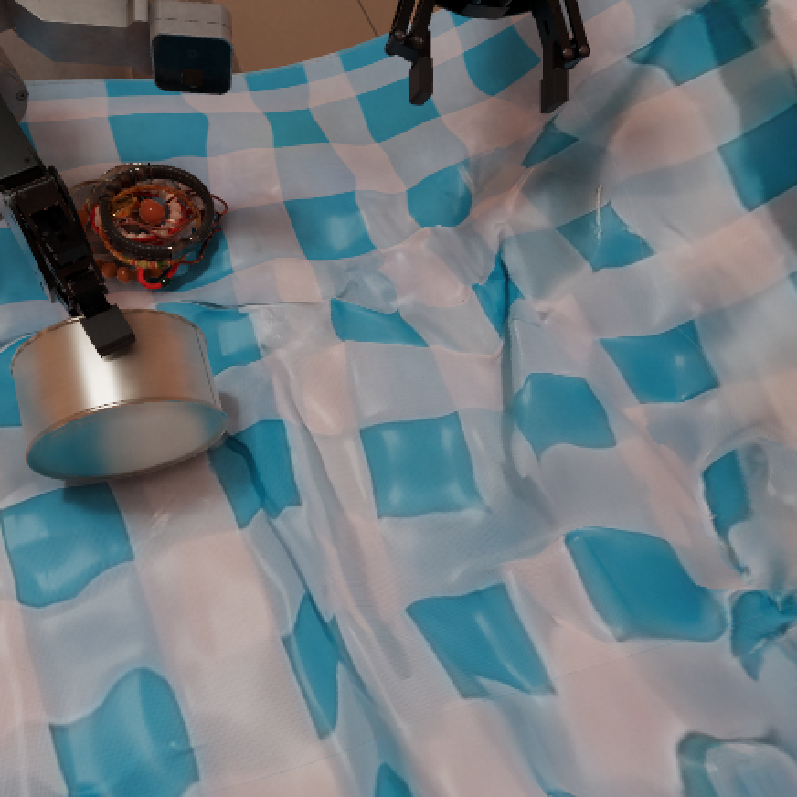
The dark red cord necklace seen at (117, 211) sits 0.496 m from the camera.
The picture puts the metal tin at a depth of 0.344 m.
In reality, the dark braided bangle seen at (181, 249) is 0.076 m wide.
